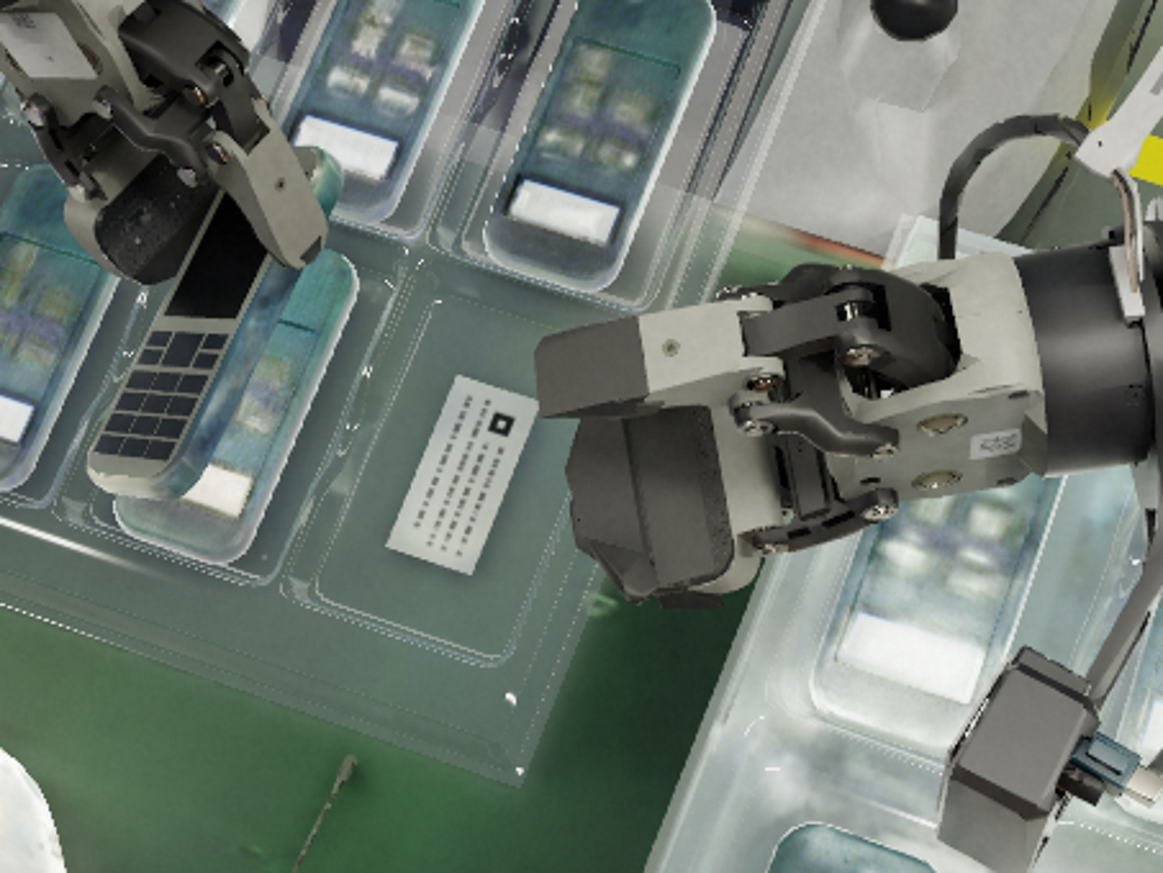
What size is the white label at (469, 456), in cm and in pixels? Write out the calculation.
Real span ≈ 7.1 cm
Edges: (428, 560), (498, 387)
Apparent span = √((498 - 428)² + (560 - 387)²) = 187 px
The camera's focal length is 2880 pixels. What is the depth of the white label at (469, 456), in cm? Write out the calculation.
Distance = focal length · real span / apparent span = 2880 · 7.1 / 187 = 109.3 cm
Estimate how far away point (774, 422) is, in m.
0.691
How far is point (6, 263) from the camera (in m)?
1.093
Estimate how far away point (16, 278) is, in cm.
109.1
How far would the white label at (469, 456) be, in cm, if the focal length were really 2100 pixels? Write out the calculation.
Distance = focal length · real span / apparent span = 2100 · 7.1 / 187 = 79.7 cm
